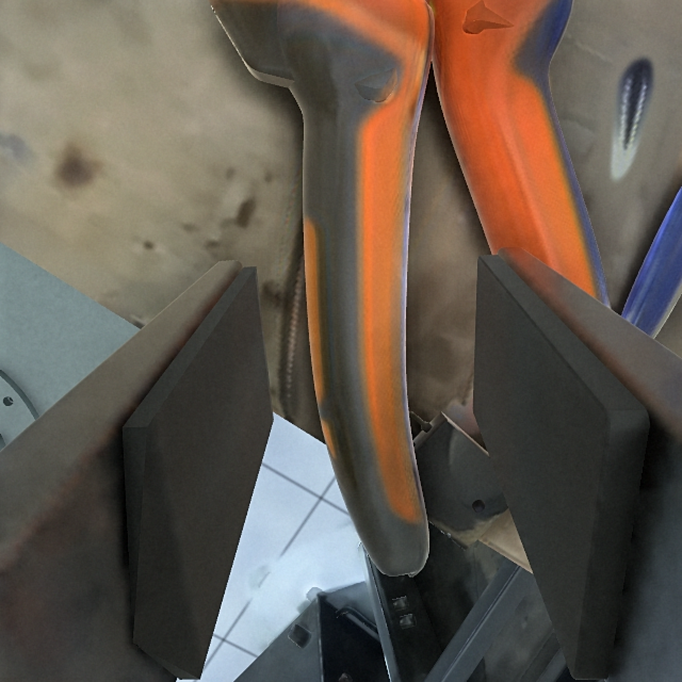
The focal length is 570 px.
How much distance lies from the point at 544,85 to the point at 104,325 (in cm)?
49.7

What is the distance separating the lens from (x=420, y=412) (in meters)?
0.127

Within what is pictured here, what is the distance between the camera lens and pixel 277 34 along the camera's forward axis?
93 mm

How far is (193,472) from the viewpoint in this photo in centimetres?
5.5

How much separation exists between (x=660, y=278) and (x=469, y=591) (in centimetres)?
81.5

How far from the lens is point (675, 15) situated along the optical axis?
11.6 centimetres

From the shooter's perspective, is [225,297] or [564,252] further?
[564,252]

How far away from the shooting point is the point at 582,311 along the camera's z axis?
0.060 meters

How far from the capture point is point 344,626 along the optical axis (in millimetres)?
987

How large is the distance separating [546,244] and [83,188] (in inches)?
3.50

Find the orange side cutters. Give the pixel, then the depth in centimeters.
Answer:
(482, 86), 9.8 centimeters

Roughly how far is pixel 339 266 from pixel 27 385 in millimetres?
521

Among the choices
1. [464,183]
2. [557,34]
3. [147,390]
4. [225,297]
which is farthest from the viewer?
[464,183]

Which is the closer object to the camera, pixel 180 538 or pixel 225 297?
pixel 180 538

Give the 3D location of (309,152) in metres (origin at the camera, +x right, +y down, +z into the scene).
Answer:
(-0.005, -0.033, 0.099)

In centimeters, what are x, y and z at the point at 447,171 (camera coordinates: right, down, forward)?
(2.2, -3.5, 11.7)

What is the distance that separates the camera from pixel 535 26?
94 millimetres

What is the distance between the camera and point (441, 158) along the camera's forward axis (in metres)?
0.117
